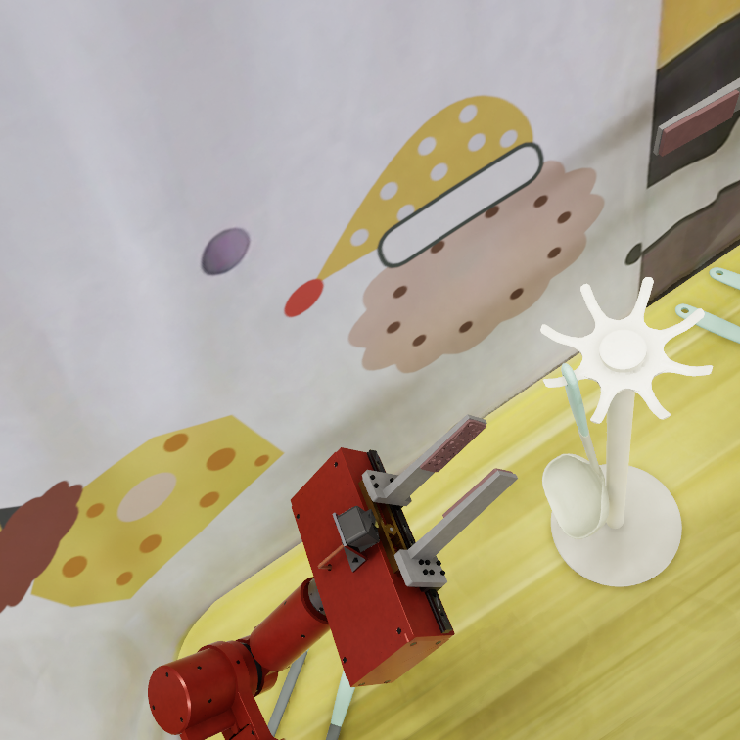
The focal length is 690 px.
the point at column 664, row 604 camera distance - 71.3 cm
the white utensil rack seen at column 624, row 539 range from camera - 74.4 cm
range to the point at column 526, row 393 - 87.5 cm
the point at column 305, row 639 depth beyond the point at column 608, row 378 - 12.6 cm
the point at column 610, row 436 camera range - 52.6 cm
the point at column 269, row 724 depth estimate - 77.3 cm
